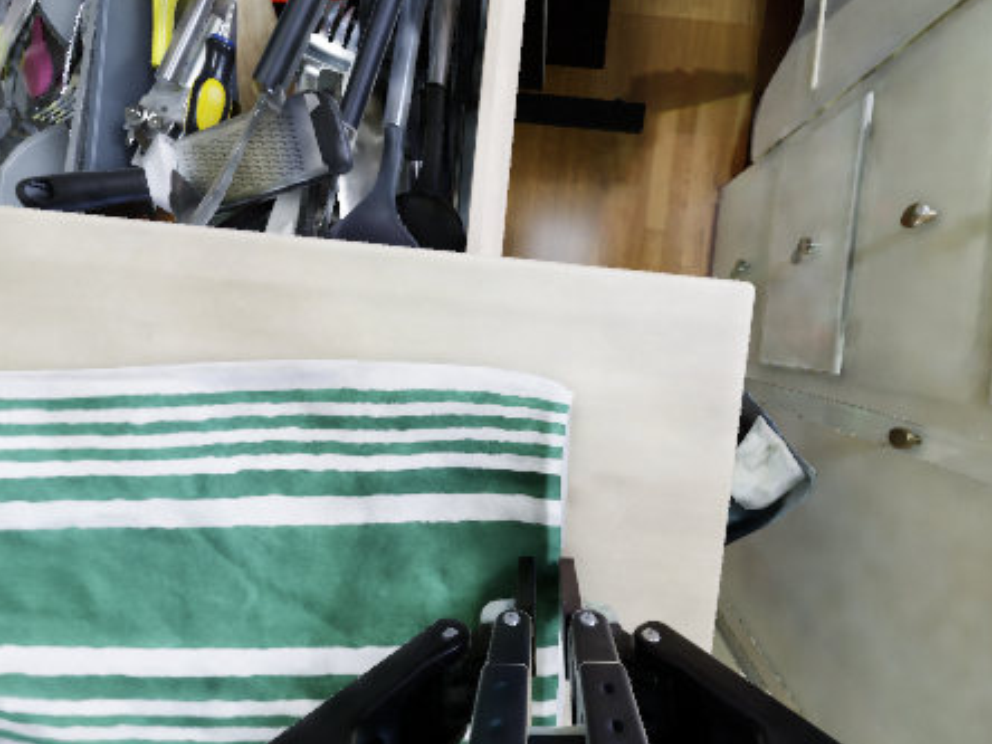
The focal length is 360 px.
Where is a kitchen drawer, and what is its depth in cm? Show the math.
Pixel: (814, 179)
Opposite edges: (799, 368), (829, 120)
Span in pixels = sqrt((829 - 799)^2 + (368 - 120)^2) = 250 px
True span ≈ 45.5 cm
Distance from the camera = focal length * true span / span in pixels = 360 * 45.5 / 250 = 65.5 cm
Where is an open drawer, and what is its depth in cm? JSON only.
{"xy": [485, 188], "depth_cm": 25.3}
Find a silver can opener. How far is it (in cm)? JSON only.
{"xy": [161, 115], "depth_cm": 31.7}
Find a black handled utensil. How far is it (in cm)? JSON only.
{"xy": [463, 92], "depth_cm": 32.1}
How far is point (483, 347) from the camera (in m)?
0.16
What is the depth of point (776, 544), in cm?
68.6
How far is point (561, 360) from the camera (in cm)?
16.0
